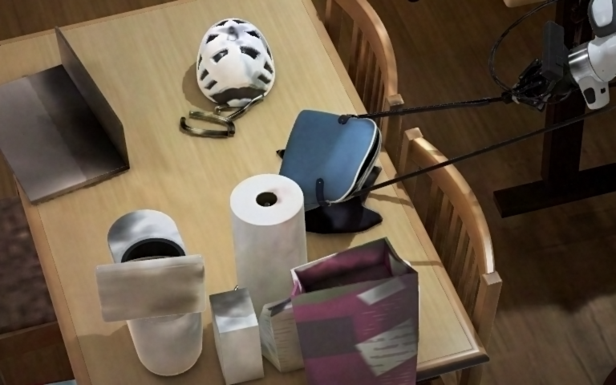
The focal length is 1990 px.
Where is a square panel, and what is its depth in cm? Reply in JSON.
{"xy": [170, 281], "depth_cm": 356.8}
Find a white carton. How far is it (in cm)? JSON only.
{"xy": [245, 340], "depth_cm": 379.8}
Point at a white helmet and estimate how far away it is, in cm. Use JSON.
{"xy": [237, 50], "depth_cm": 438.5}
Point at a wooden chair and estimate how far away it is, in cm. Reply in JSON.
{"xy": [487, 273], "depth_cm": 391.8}
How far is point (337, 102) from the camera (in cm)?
443.6
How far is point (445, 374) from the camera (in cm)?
486.6
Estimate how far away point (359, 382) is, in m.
3.83
